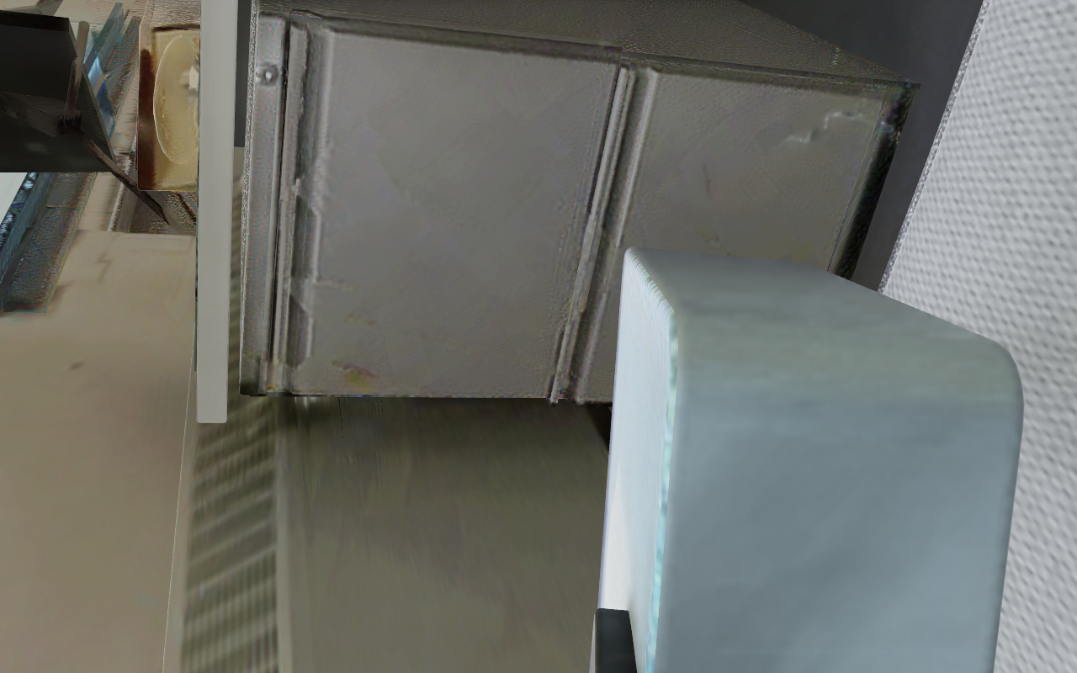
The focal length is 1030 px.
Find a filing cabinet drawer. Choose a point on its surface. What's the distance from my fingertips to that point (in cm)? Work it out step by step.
Where the fingertips would meet: pixel (756, 671), depth ~ 16.1 cm
Filing cabinet drawer: pixel (487, 184), depth ~ 99.8 cm
Ahead = object depth - fingertip depth = 99.8 - 16.1 = 83.7 cm
Right of the fingertips ~ -8.3 cm
Down from the fingertips ~ -19.9 cm
Straight-line distance = sqrt(ahead**2 + right**2 + down**2) = sqrt(83.7**2 + (-8.3)**2 + (-19.9)**2) = 86.4 cm
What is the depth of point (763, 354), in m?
0.12
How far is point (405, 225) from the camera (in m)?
1.00
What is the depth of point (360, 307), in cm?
102.8
